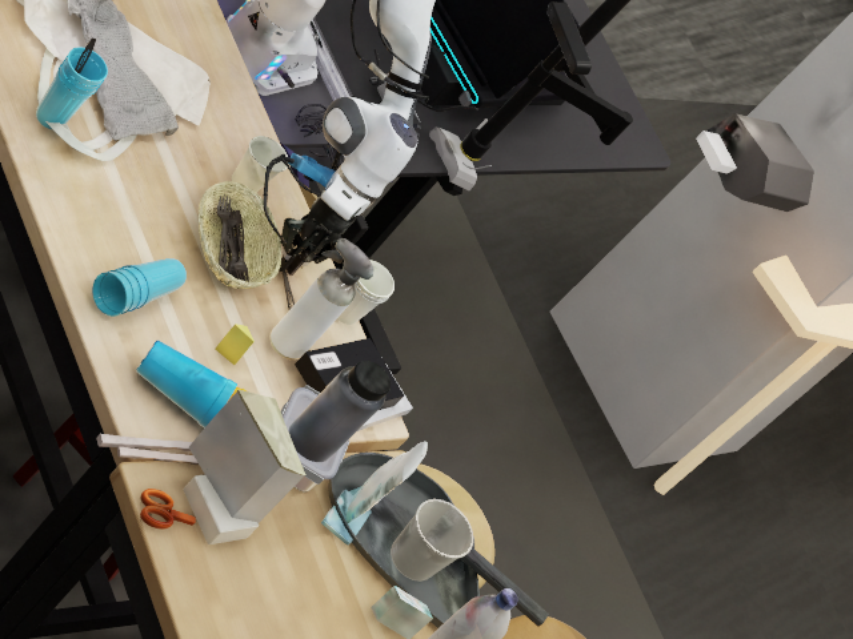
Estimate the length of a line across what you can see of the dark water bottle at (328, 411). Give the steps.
Physical size ≈ 8.7 cm
Opposite edges: (314, 398), (352, 435)
Size in pixels = sqrt((352 - 314)^2 + (435 - 398)^2) = 53 px
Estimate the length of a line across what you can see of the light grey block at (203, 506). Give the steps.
Physical size ≈ 12.2 cm
Opposite edges: (183, 488), (239, 539)
Size in pixels = sqrt((239 - 183)^2 + (539 - 488)^2) = 76 px
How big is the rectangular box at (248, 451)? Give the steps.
Physical size ≈ 17.4 cm
Opposite edges: (222, 408), (279, 500)
Size in pixels = sqrt((279 - 222)^2 + (500 - 408)^2) = 108 px
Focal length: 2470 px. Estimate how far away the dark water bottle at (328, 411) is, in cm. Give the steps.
Distance from the camera = focal length * physical size / size in pixels = 2470 * 8.7 / 53 = 405.5 cm
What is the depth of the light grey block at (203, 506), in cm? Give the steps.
Distance from the camera = focal length * physical size / size in pixels = 2470 * 12.2 / 76 = 396.5 cm
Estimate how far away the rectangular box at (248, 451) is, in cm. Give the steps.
Distance from the camera = focal length * physical size / size in pixels = 2470 * 17.4 / 108 = 397.9 cm
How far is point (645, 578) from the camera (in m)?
5.967
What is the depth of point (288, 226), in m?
4.342
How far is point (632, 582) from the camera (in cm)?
593.2
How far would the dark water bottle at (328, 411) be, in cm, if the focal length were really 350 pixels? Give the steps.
Distance from the camera = focal length * physical size / size in pixels = 350 * 8.7 / 53 = 57.5 cm
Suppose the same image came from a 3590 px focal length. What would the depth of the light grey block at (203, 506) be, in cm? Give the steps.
Distance from the camera = focal length * physical size / size in pixels = 3590 * 12.2 / 76 = 576.3 cm
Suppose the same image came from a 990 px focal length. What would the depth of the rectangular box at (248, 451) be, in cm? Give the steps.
Distance from the camera = focal length * physical size / size in pixels = 990 * 17.4 / 108 = 159.5 cm
